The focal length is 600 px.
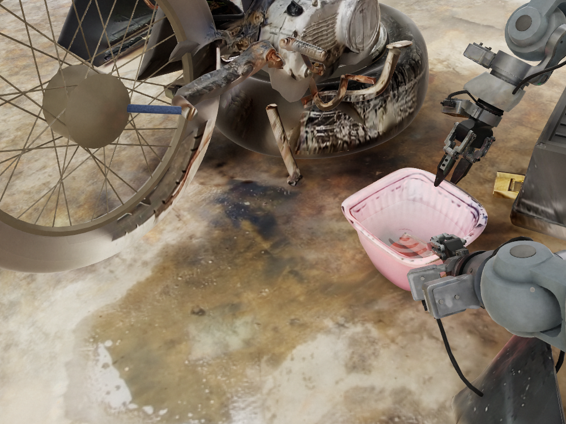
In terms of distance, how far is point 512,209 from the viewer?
3.804 ft

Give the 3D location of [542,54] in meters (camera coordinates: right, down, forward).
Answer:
(0.421, -0.256, 0.970)

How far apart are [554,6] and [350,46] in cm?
38.9

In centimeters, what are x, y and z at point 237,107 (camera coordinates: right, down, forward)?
(-10.3, -23.3, 133.8)

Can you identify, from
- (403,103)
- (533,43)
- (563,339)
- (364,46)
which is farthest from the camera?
(403,103)

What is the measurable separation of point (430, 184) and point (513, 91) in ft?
0.724

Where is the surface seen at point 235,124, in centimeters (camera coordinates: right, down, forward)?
(-10.9, -20.2, 137.3)

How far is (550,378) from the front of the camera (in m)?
0.703

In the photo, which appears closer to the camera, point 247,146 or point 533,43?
point 533,43

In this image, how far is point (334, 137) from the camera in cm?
132.5

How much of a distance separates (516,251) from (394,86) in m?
0.743

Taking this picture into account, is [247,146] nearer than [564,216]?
No

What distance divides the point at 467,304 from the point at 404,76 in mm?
739

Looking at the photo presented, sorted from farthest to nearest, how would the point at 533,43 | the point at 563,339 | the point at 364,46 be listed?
the point at 364,46, the point at 533,43, the point at 563,339

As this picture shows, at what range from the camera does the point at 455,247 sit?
0.835 m

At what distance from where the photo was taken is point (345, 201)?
42.78 inches

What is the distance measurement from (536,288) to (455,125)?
48.9 cm

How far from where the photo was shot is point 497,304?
0.637m

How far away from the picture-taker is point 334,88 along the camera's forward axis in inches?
50.28

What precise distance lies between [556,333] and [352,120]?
30.10 inches

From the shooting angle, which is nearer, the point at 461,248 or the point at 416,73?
the point at 461,248

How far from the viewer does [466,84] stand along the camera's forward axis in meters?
1.042

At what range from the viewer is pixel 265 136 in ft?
4.411
